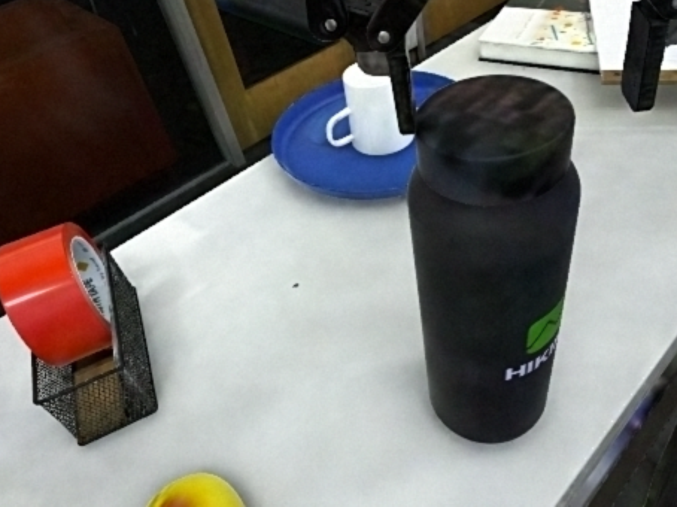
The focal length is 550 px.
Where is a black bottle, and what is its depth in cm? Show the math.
Location: (483, 336)
Endpoints: (419, 304), (563, 301)
Apparent span = √((563 - 419)² + (304 - 301)²) = 144 px
Actual span ≈ 7.5 cm
Depth = focal length × actual span / apparent span = 550 × 7.5 / 144 = 28.6 cm
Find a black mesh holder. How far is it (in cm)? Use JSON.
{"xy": [126, 295], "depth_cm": 46.3}
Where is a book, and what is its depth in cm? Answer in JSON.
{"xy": [530, 20], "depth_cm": 75.9}
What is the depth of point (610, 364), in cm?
39.4
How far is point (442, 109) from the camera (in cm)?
24.0
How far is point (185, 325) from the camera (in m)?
0.471
